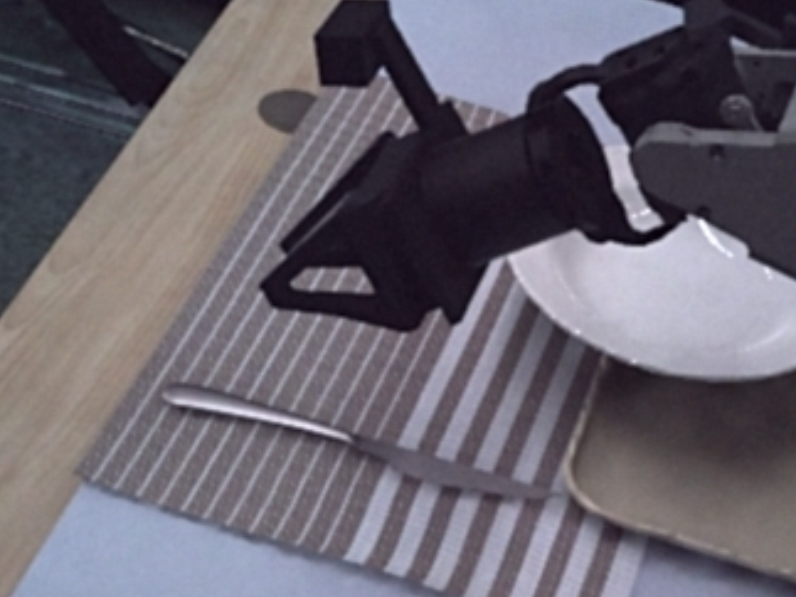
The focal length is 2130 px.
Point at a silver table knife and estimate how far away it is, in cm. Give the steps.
Pixel: (467, 474)
Edge pixels: (165, 388), (537, 500)
Span in pixels = sqrt((537 - 165)^2 + (500 - 388)^2) = 388 px
Physical span ≈ 21.5 cm
Distance from the camera = focal length * physical span / span in pixels = 2130 * 21.5 / 388 = 118.0 cm
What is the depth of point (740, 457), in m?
1.235
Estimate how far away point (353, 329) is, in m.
1.260
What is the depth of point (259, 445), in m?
1.171
